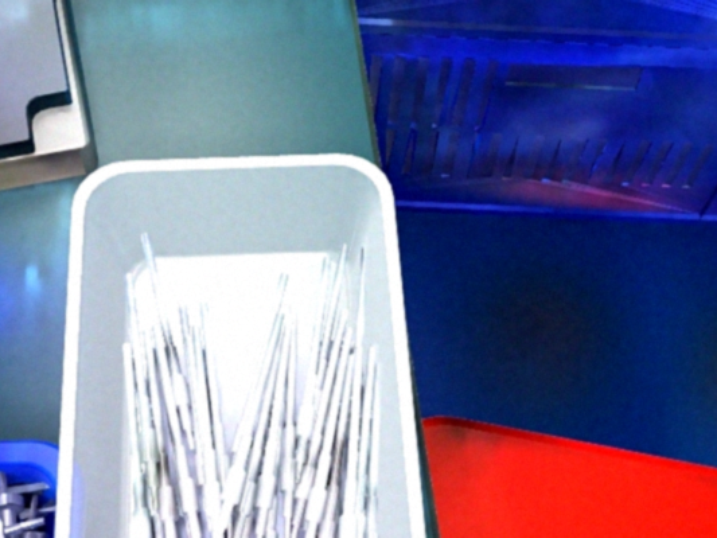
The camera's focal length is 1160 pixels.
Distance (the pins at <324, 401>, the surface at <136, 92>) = 0.198 m
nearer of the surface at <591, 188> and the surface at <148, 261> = the surface at <148, 261>
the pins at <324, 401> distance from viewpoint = 0.473 m
